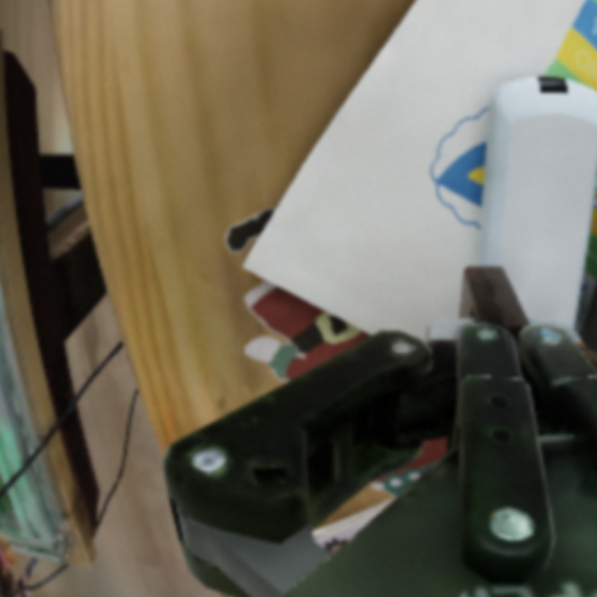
Depth comparison of the surface at 530,1 and the surface at 105,229: the farther is the surface at 105,229.
Judging by eye, the surface at 534,204 is 18.3 cm from the camera.
The z-distance from the camera to the surface at 480,299 is 14.2 cm.
From the viewpoint of this photo, the surface at 157,286 is 24.1 cm away.
Seen from the camera, the surface at 589,435 lies at a depth of 8.7 cm.
As the crow flies, the surface at 534,204 to the surface at 105,229 is 16.1 cm.
The scene depth at the surface at 539,559 is 6.6 cm.
